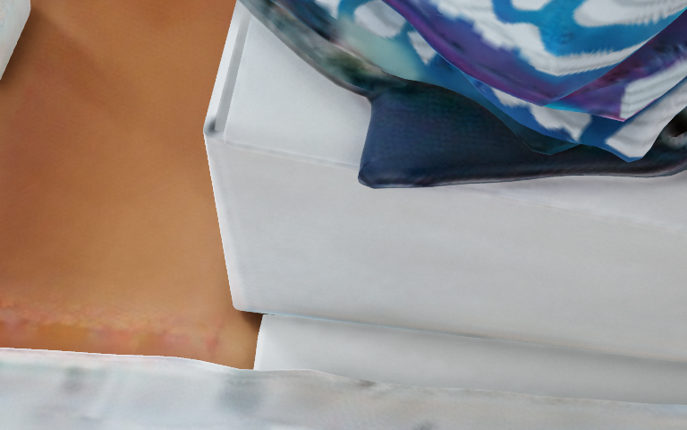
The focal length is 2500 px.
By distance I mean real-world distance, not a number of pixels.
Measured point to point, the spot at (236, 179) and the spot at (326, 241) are 4.1 cm apart.
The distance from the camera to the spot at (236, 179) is 80.8 cm.
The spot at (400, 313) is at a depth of 87.0 cm.
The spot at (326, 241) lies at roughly 83.0 cm from the camera.
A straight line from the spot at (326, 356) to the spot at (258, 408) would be 4.1 cm long.
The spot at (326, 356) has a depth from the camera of 87.6 cm.
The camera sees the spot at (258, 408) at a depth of 84.5 cm.
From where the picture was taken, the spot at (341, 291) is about 86.0 cm away.
